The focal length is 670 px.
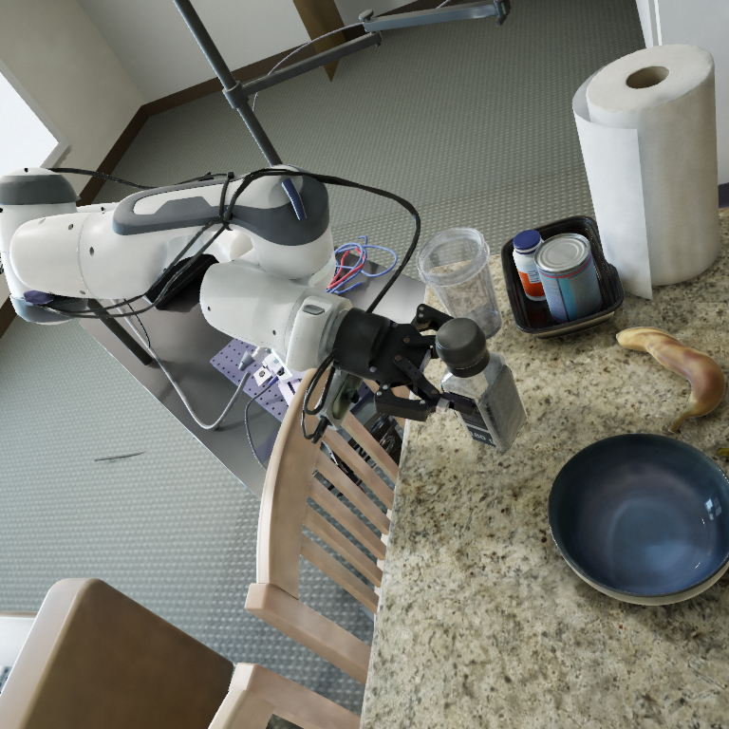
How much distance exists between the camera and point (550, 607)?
2.371 ft

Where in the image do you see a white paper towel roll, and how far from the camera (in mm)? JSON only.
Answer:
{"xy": [633, 113], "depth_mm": 758}

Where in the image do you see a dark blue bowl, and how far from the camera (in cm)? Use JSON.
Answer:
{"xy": [665, 518], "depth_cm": 72.3}

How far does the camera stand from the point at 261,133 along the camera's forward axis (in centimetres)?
149.0

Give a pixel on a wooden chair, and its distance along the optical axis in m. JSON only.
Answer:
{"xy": [276, 563], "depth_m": 0.825}

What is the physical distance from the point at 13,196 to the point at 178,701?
126.3cm

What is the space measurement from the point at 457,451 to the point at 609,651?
0.312 metres

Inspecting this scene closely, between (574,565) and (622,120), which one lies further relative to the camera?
(622,120)

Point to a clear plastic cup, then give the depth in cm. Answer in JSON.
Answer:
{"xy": [449, 268], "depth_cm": 100.1}

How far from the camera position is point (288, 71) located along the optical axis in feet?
4.528

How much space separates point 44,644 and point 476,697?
1018 millimetres

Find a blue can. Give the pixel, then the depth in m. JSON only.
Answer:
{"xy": [571, 296], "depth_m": 0.909}

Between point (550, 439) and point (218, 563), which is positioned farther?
point (218, 563)

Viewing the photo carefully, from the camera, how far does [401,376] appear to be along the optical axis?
0.733 meters

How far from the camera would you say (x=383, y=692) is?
2.416ft

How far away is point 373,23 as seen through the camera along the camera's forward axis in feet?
4.223

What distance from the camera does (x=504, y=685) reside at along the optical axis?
691 millimetres

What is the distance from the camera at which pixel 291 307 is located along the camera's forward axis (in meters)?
0.750

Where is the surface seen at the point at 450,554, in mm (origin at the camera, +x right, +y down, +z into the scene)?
(104, 231, 810)

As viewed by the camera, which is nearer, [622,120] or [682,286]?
[622,120]

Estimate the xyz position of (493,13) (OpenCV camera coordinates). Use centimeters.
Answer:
(21.7, -59.2, 112.6)

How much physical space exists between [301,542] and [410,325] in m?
0.346
